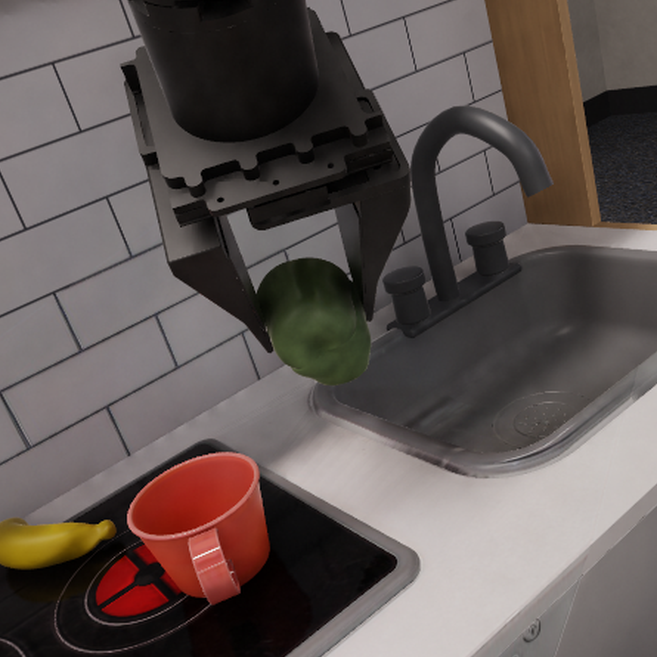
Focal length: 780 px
<question>I'd like to know the distance between the green bell pepper located at [328, 304] and the red cup located at [219, 557].</question>
<answer>0.107 m</answer>
<question>What is the depth value of the red cup located at [219, 557]?</question>
<answer>0.291 m</answer>
<question>Between the yellow banana located at [49, 547] and the green bell pepper located at [328, 304], what's closest to the camera?</question>
<answer>the green bell pepper</answer>
<question>What depth does the camera see the point at [325, 532] at?</question>
<answer>0.345 m</answer>
<question>In terms of distance to the camera, which is greater: the point at [625, 347] or the point at [76, 616]?</question>
<answer>the point at [625, 347]</answer>
<question>Estimate the true distance between the point at [650, 591] and the yellow banana located at [49, 547].</question>
<answer>0.274 m</answer>
<question>Which lies at the greater depth: the point at [650, 591] or the point at [582, 211]?</question>
<answer>the point at [582, 211]</answer>
